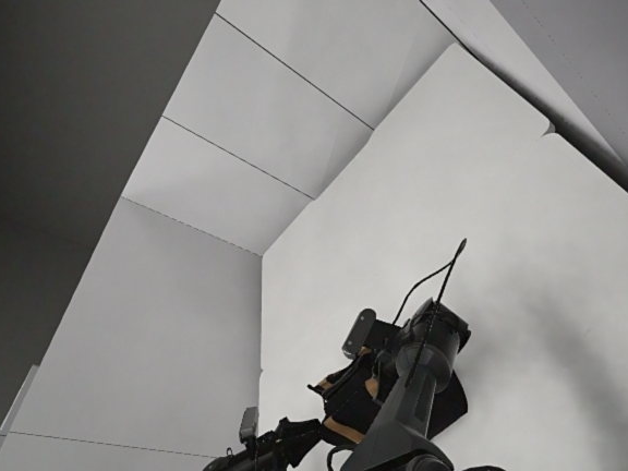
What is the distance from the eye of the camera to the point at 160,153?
4.720ft

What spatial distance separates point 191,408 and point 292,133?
3.290 feet

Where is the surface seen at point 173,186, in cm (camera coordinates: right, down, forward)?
(-56.7, -19.7, 154.5)

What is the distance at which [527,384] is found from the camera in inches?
25.26

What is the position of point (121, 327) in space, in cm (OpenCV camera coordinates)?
(-61.0, 29.2, 121.3)

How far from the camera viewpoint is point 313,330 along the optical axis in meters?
1.228

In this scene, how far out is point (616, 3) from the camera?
0.220 m

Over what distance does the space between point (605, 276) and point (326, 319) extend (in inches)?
29.74

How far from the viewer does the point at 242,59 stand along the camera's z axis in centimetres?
124.2

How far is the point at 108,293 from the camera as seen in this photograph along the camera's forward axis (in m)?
1.258

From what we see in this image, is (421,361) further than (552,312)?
No

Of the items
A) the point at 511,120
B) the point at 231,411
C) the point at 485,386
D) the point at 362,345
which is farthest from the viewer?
the point at 231,411

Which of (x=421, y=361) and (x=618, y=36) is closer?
(x=618, y=36)

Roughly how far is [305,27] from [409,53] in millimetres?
359

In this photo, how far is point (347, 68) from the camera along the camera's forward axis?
1.288 m

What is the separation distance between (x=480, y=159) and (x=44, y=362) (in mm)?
1256

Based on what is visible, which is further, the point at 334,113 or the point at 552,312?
the point at 334,113

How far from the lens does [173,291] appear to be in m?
1.419

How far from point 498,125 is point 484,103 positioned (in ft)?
0.363

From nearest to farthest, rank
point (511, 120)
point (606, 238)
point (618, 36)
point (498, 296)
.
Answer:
point (618, 36) → point (606, 238) → point (498, 296) → point (511, 120)

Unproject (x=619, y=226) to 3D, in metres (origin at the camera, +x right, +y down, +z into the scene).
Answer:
(0.510, -0.016, 0.622)

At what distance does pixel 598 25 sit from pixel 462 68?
0.978 m

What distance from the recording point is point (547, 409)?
602mm
